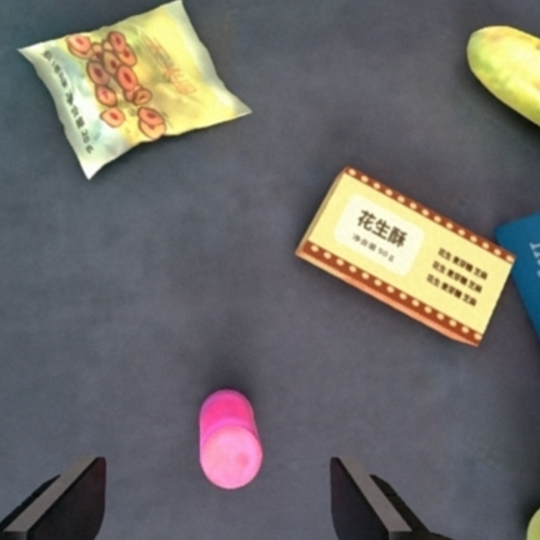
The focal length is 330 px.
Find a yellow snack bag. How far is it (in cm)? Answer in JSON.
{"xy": [101, 108], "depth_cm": 19.9}
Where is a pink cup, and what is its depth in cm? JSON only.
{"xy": [226, 459], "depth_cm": 14.7}
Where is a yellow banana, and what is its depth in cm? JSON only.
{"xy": [533, 70], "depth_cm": 20.8}
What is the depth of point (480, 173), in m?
0.231
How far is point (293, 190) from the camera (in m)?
0.219
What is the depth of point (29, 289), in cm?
19.9
